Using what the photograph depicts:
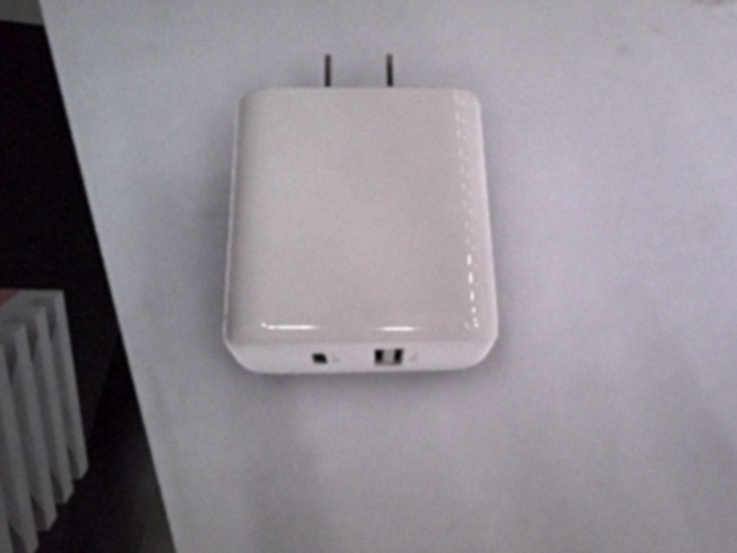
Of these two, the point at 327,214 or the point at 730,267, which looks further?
the point at 730,267

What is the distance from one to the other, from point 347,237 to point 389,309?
0.58 inches

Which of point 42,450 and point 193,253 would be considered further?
point 193,253

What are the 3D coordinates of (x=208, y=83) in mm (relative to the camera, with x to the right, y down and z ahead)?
(-37, -45, 168)

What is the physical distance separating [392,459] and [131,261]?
6.8cm

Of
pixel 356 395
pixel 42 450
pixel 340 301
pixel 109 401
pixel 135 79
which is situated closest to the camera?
pixel 42 450

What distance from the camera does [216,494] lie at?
13.7 centimetres

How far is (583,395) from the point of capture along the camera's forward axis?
14.2cm

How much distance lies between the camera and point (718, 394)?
0.467ft

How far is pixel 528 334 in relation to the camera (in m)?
0.147

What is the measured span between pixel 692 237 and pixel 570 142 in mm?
34

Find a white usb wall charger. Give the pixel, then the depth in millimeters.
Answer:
(364, 275), 121 millimeters

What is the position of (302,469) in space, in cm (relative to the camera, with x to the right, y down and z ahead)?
(-1.2, 3.7, 13.8)

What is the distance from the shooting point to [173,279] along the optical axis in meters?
0.151

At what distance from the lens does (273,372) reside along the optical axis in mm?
140

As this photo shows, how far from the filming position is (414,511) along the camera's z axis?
13.5cm

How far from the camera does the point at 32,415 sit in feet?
0.215

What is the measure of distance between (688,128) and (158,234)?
4.76 inches
